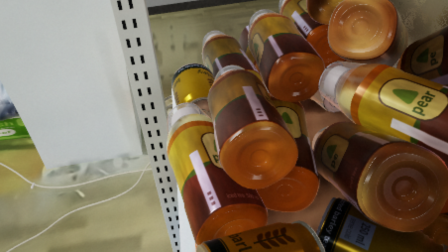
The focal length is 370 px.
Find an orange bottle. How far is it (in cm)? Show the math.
Pixel: (414, 184)
Opposite edges: (364, 216), (391, 136)
Apparent size = sqrt((391 - 364)^2 + (216 - 136)^2) = 84 px
Real size ≈ 6.5 cm
Depth = focal length * real size / apparent size = 370 * 6.5 / 84 = 28.6 cm
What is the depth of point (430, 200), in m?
0.272
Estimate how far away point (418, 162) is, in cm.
26.9
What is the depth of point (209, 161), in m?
0.361
